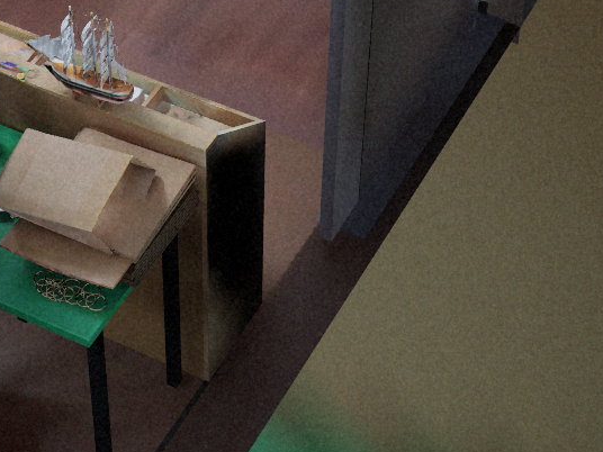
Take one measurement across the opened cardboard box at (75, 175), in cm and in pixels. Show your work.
Physical size ≈ 22.0 cm
Opposite edges: (53, 231), (88, 144)
Size in pixels = √((88 - 53)² + (231 - 144)²) = 94 px
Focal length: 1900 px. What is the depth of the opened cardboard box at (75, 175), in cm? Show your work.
Depth = focal length × physical size / size in pixels = 1900 × 22.0 / 94 = 444.7 cm
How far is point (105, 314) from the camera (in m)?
4.407
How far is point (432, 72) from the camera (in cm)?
586.7
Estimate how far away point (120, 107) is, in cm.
461.0
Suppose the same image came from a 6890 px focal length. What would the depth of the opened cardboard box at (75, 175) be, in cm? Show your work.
Depth = focal length × physical size / size in pixels = 6890 × 22.0 / 94 = 1612.6 cm
